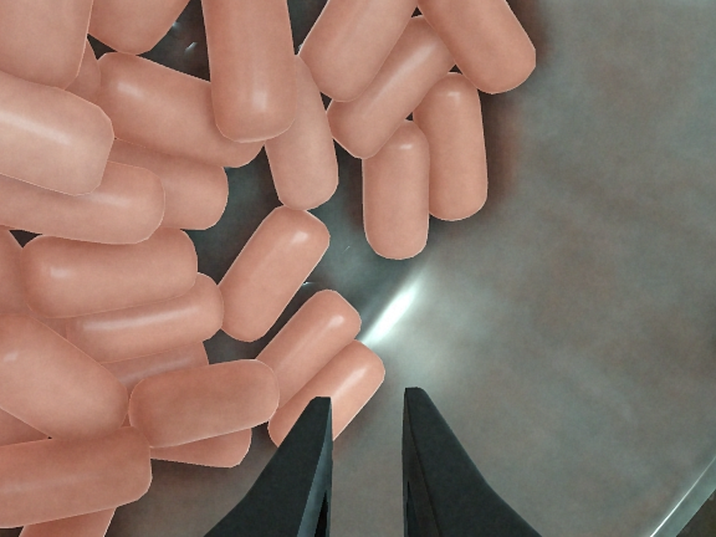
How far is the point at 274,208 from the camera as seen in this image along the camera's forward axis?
188 millimetres

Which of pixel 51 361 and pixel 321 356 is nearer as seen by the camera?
pixel 51 361

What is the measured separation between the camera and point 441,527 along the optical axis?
0.07m

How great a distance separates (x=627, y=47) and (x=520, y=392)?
0.10 m

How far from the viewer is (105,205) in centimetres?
13.3

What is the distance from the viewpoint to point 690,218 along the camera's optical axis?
0.539 feet

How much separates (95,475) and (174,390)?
0.03 meters

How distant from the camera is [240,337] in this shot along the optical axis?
18.2 centimetres

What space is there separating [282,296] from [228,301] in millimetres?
14

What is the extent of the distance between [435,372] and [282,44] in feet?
0.36

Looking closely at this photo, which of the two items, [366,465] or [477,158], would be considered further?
[366,465]

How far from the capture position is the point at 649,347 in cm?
17.5

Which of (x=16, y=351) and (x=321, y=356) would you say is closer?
(x=16, y=351)

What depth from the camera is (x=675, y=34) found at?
0.491 feet

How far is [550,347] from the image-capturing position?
19.3 centimetres

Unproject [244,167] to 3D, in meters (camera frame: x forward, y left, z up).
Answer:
(0.178, 0.030, 0.027)

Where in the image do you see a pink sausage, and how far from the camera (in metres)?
[388,190], 0.183 metres

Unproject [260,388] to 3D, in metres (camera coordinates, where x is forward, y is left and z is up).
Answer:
(0.180, 0.026, -0.032)
